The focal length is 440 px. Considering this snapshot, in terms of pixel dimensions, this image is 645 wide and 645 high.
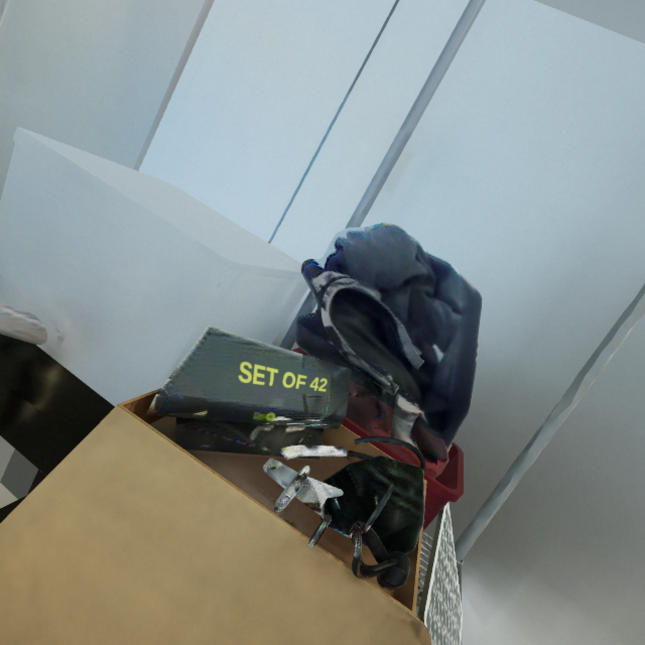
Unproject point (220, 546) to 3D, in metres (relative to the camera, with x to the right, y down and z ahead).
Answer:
(-0.085, 0.186, 0.366)

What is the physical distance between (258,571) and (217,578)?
0.114 feet

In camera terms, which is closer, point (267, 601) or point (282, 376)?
point (267, 601)

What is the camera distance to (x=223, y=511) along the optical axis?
370mm

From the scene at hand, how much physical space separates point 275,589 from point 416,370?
39.8cm

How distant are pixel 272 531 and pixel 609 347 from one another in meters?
0.658

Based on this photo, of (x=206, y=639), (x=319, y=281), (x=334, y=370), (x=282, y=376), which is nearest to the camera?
(x=206, y=639)

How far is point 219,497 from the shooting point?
372 millimetres

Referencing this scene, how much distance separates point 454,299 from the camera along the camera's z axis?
0.662 metres

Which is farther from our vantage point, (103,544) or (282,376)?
(282,376)

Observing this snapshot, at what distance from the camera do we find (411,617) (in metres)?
0.346

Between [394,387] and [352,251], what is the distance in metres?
0.233

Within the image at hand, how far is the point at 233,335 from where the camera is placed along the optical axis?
0.543 meters

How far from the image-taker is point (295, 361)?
0.565 meters

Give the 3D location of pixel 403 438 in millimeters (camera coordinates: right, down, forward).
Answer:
(117, 168, 639)

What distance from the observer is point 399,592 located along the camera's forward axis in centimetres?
41.7

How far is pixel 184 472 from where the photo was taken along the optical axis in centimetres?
37.8
